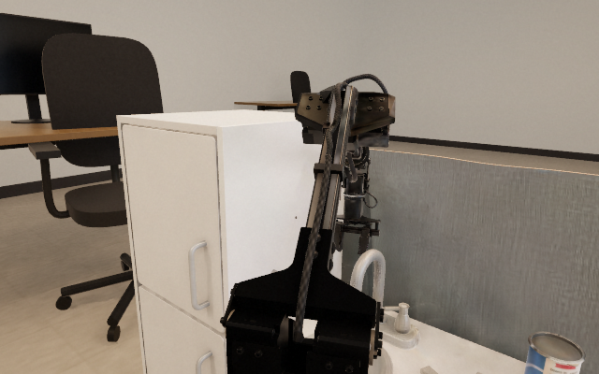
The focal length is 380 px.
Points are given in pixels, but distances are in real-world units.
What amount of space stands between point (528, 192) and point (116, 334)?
4.693 ft

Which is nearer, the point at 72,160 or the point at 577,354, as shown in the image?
the point at 577,354

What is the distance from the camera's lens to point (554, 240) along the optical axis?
0.597 meters

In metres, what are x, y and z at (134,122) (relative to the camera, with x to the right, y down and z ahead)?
(-0.279, -0.110, 0.648)

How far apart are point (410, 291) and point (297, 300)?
23.53 inches

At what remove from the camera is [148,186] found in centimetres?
65.8

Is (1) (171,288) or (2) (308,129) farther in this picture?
(1) (171,288)

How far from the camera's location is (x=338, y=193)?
1.063 ft

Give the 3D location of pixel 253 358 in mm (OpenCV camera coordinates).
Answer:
(-29, 108, 241)

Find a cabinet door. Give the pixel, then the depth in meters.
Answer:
(161, 171), 0.623 meters

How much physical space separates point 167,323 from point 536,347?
1.980 ft

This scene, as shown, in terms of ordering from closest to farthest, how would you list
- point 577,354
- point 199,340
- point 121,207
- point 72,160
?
point 577,354
point 199,340
point 121,207
point 72,160

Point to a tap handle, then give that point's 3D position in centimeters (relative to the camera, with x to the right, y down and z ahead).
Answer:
[403, 326], at (17.9, 24.0, 65.7)

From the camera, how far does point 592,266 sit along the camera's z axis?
57.3 centimetres

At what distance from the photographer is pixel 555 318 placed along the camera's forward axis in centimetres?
62.4

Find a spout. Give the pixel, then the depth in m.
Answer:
(380, 260), 0.655 m

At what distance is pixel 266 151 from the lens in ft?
1.902

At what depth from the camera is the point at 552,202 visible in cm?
58.6

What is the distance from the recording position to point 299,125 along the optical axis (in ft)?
2.072

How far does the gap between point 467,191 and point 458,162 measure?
0.173ft
